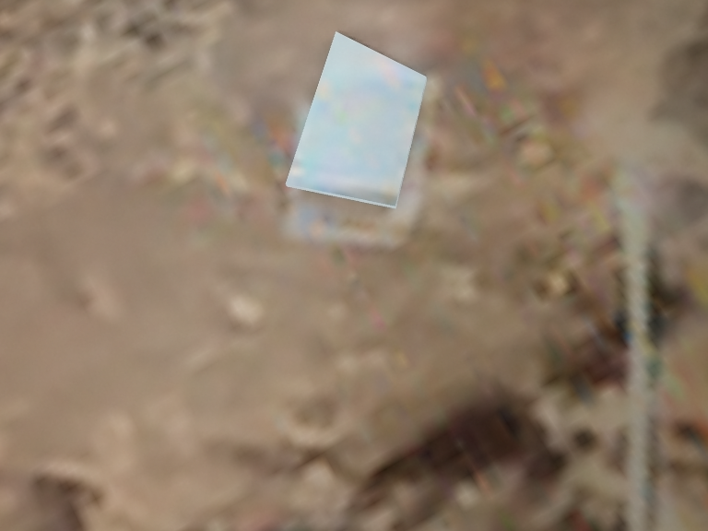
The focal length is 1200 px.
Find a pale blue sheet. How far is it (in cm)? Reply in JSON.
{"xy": [336, 151], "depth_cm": 30.4}
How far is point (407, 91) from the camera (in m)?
0.306
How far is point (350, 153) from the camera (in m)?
0.304
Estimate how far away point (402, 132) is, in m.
0.304
